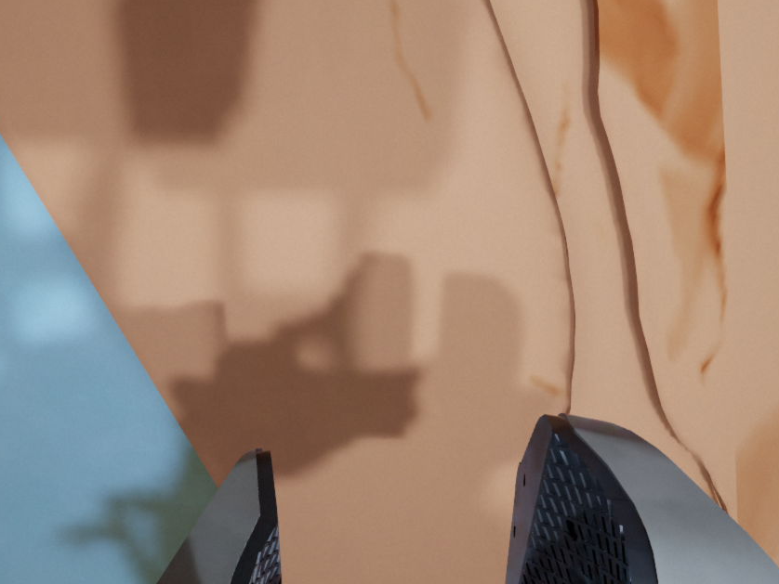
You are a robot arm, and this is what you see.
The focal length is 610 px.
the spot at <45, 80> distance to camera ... 14 cm.
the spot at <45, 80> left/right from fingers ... 8 cm left.
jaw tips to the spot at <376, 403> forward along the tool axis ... 6 cm.
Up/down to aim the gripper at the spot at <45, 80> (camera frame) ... Up.
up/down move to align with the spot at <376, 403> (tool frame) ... 5 cm down.
